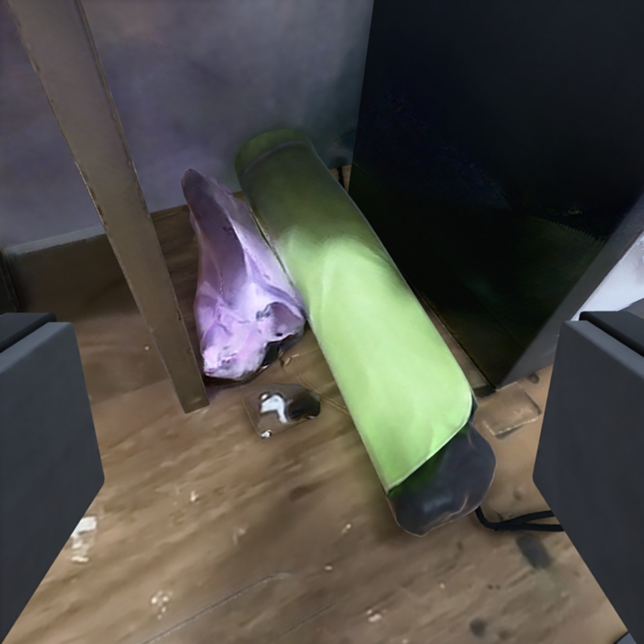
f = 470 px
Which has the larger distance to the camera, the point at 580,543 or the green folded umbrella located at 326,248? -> the green folded umbrella located at 326,248
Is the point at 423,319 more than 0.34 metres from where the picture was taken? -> no
